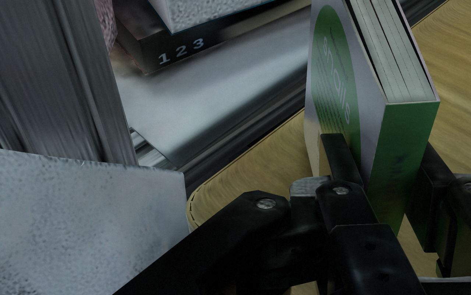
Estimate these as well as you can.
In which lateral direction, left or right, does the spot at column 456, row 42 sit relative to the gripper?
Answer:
In this image, the spot at column 456, row 42 sits on the gripper's right.
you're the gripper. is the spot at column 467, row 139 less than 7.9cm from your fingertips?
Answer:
No
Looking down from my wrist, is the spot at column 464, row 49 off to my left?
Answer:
No
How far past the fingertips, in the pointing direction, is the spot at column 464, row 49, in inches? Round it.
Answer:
Moving straight along its axis, the tool tip reaches the level of the spot at column 464, row 49 after 6in.
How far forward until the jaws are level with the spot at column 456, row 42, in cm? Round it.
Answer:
Projected onto the approach axis, the distance from the fingertips to the spot at column 456, row 42 comes to 16cm.
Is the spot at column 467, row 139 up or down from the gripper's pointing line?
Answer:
In the gripper's own frame, the vertical direction toward the spot at column 467, row 139 is down.
